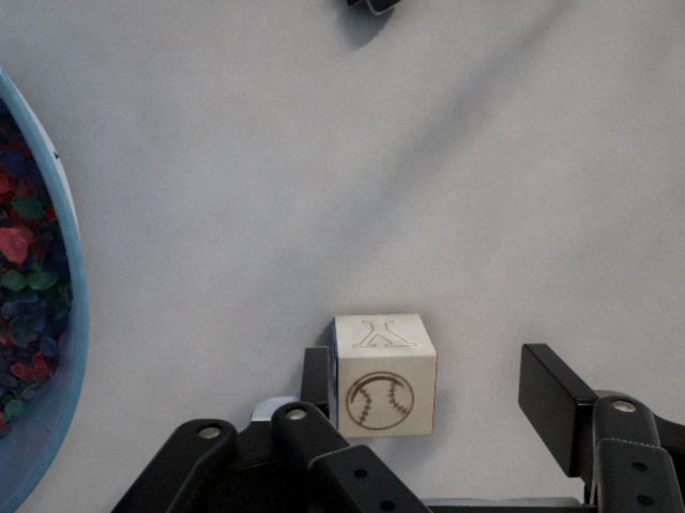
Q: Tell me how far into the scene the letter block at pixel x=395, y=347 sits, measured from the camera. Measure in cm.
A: roughly 16.5 cm
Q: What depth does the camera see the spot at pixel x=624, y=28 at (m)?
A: roughly 0.165 m
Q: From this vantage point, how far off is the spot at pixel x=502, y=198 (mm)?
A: roughly 179 mm
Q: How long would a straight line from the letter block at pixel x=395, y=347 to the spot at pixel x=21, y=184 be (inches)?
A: roughly 4.3 in
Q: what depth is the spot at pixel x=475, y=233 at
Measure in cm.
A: roughly 18.2 cm
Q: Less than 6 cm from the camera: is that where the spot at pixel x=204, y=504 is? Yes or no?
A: no
